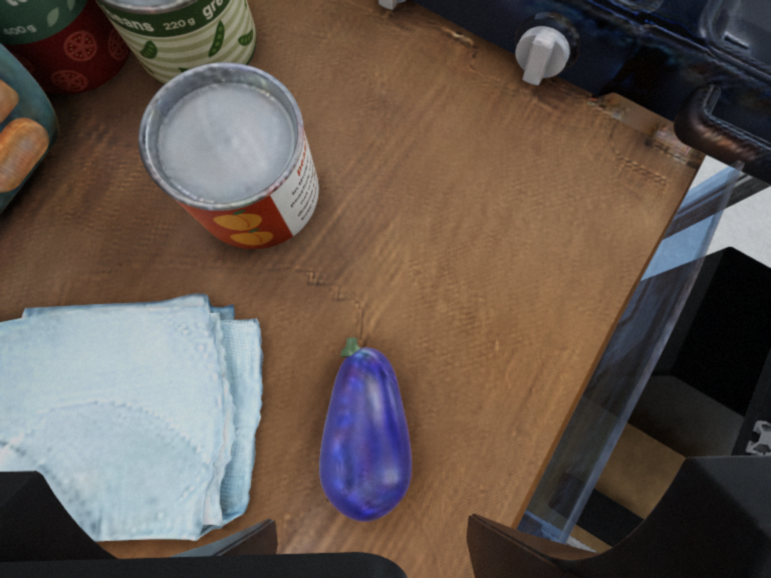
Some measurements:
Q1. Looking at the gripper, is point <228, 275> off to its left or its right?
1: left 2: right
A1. 1: left

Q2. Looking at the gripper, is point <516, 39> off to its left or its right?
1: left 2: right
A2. 2: right

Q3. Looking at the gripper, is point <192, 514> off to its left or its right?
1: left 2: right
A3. 1: left

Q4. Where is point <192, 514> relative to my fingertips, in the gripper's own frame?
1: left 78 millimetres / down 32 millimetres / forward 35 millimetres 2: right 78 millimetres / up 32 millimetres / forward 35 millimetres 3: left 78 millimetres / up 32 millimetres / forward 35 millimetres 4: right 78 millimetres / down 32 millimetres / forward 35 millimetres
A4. 1: left 78 millimetres / down 32 millimetres / forward 35 millimetres

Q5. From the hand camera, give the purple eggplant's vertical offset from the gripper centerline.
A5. Up 13 millimetres

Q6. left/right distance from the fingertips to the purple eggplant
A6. Left 8 millimetres

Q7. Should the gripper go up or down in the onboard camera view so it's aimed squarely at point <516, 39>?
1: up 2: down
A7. 1: up

